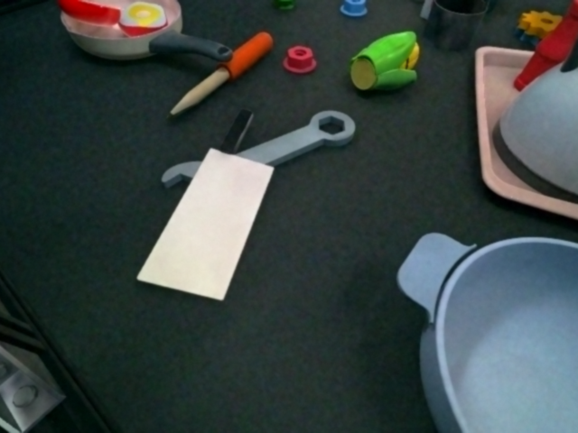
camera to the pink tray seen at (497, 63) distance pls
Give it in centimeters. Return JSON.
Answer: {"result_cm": 34.0}
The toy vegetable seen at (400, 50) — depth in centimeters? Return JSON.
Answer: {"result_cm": 28.1}
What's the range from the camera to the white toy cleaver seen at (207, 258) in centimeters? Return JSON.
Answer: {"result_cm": 19.6}
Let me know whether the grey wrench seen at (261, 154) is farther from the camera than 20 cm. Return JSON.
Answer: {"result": true}
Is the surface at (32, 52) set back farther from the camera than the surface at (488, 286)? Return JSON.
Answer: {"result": true}
